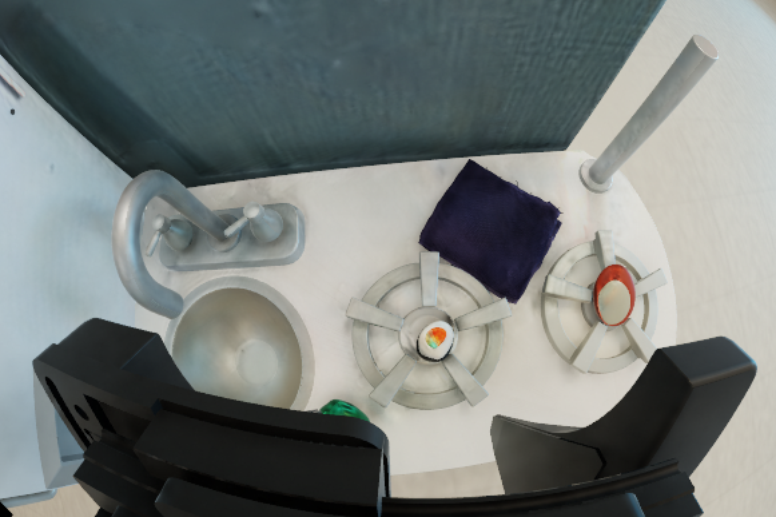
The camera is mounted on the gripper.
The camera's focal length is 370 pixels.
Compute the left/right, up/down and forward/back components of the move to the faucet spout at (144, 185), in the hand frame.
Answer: 16.9 cm to the left, 8.9 cm up, 7.8 cm forward.
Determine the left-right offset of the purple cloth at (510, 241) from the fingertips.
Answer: 9.2 cm to the right.
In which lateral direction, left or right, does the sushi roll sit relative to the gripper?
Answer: Right.
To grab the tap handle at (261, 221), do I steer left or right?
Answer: Left.
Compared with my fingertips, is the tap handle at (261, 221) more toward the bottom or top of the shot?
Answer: Top.
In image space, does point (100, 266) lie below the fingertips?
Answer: No.
